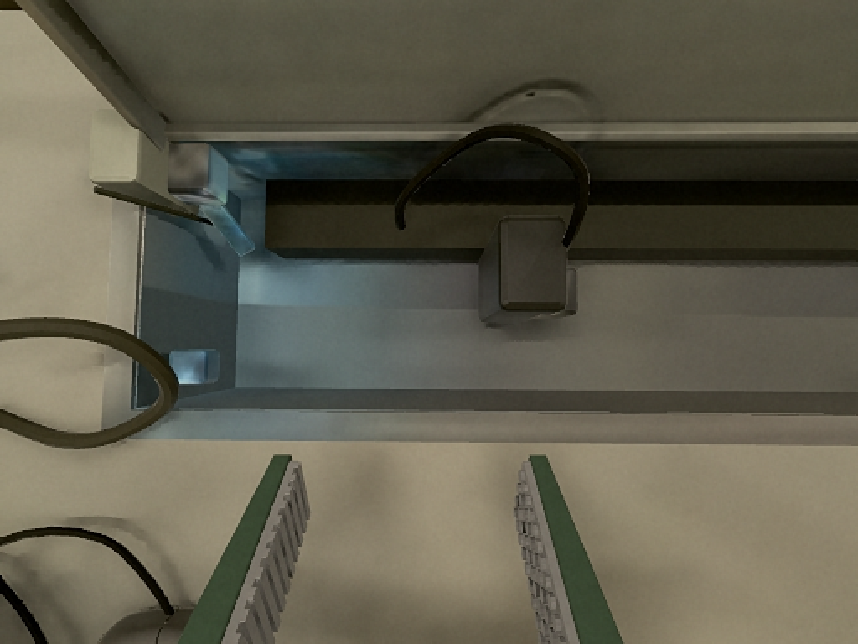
**Question:** To center the black mouse cord @ column 39, row 532 on the gripper's axis, what sideways and vertical motion is required?
**Answer:** 13.8 centimeters left and 4.2 centimeters down.

**Question:** Quick check: fingertips to the black mouse cord @ column 39, row 532, along the approach axis, how far?
**Answer:** Looks like 1.2 centimeters.

**Question:** Tell me the sideways distance I'd have to cover to line up with the black adapter cable @ column 495, row 129.
**Answer:** Estimate: 2.9 centimeters right.

**Question:** Please state the horizontal and vertical adjustment that aligns the gripper's axis with the spot at pixel column 69, row 76.
**Answer:** Just 15.3 centimeters left and 10.5 centimeters up.

**Question:** Given the gripper's current pointing direction, how far ahead of the fingertips is the black adapter cable @ column 495, row 129?
**Answer:** About 7.9 centimeters along the axis.

**Question:** Determine the lateral and vertical displacement of the end effector required to align it with the spot at pixel column 501, row 118 in the end effector's frame.
**Answer:** You'd go 3.5 centimeters right and 9.0 centimeters up.

